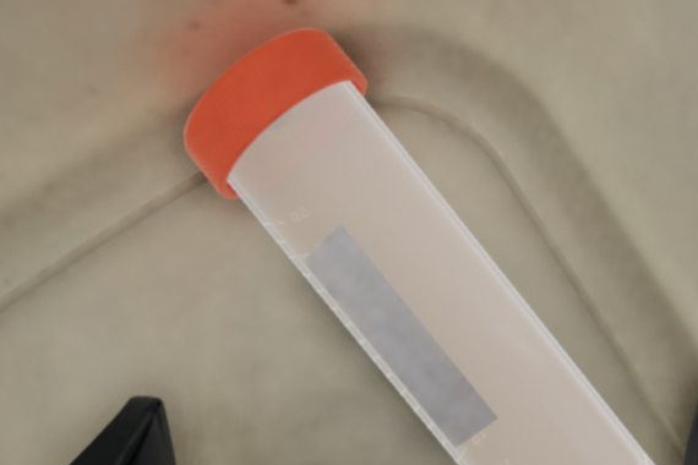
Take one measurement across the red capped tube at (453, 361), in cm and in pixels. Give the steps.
True size ≈ 2.8 cm
Edge pixels: (406, 400), (527, 303)
Size in pixels = √((527 − 406)² + (400 − 303)²) = 155 px
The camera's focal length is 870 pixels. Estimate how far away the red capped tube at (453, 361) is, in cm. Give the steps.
Depth = focal length × true size / size in pixels = 870 × 2.8 / 155 = 15.7 cm
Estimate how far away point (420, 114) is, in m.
0.180
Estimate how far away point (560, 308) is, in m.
0.177
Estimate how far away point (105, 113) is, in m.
0.164
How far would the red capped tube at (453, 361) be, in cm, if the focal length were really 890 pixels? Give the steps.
Depth = focal length × true size / size in pixels = 890 × 2.8 / 155 = 16.1 cm
